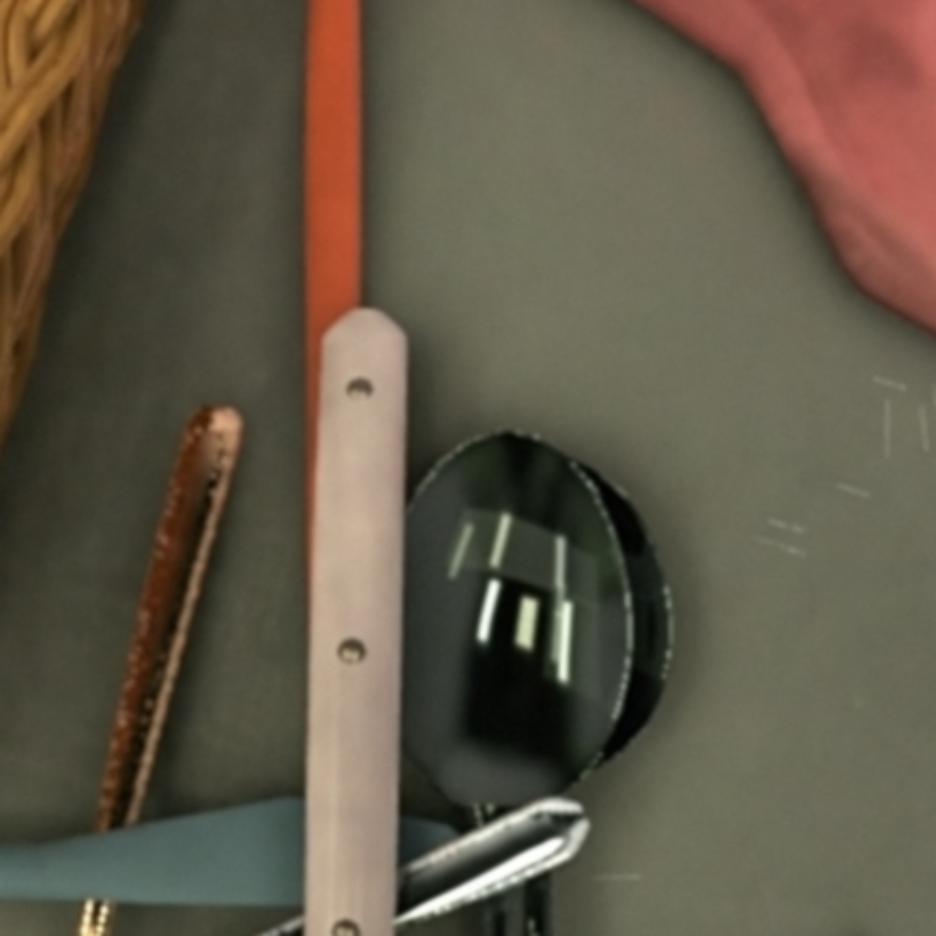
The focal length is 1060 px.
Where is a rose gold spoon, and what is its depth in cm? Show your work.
Location: (119, 806)
Edge pixels: (104, 830), (220, 408)
Size in pixels = sqrt((220 - 104)**2 + (830 - 408)**2) = 438 px
Physical size ~ 7.3 cm
Distance from the camera = focal length * physical size / size in pixels = 1060 * 7.3 / 438 = 17.7 cm
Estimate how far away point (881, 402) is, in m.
0.18
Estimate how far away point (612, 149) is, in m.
0.19
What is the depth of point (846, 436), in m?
0.18
